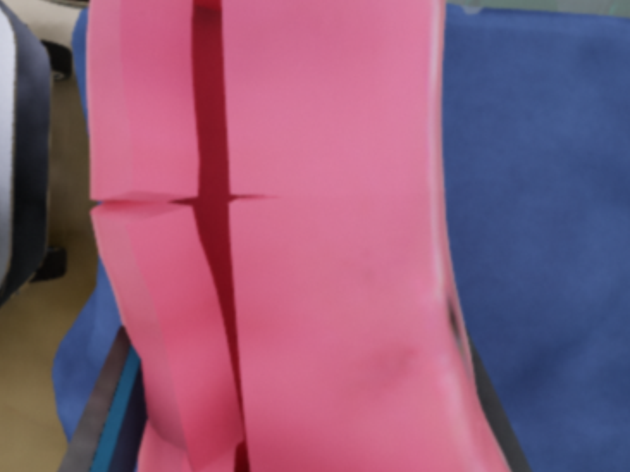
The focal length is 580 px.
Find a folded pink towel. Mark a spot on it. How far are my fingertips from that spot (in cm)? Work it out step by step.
Where the fingertips would meet: at (292, 357), depth ≈ 13.0 cm
Folded pink towel: at (317, 157), depth ≈ 9.4 cm
Forward = object depth - fingertip depth = 9.4 - 13.0 = -3.6 cm
Right of the fingertips ≈ 0.4 cm
Down from the fingertips ≈ -4.4 cm
Distance = √(forward² + right² + down²) = √((-3.6)² + 0.4² + (-4.4)²) = 5.7 cm
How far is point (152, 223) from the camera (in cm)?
11.0
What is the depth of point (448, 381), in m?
0.10
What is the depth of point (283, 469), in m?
0.10
